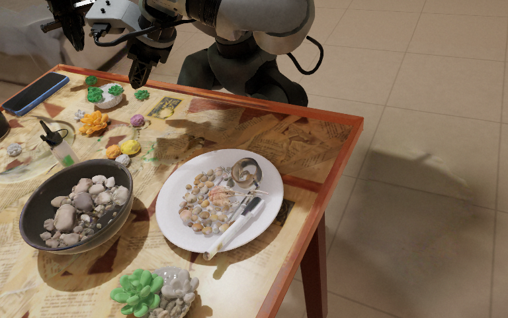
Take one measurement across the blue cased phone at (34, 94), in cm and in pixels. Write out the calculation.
Actual size ≈ 14.0 cm
Edge pixels: (9, 112), (64, 75)
Size in the image = √((64 − 9)² + (112 − 75)²) = 66 px
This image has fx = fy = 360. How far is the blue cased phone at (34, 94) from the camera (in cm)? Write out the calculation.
Distance from the camera = focal length × actual size / size in the image = 360 × 14.0 / 66 = 76.4 cm
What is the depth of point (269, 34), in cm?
40.0
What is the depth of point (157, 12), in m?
0.508
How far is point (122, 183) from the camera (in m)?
0.542
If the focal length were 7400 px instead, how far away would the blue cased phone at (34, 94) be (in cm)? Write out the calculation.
Distance from the camera = focal length × actual size / size in the image = 7400 × 14.0 / 66 = 1569.7 cm
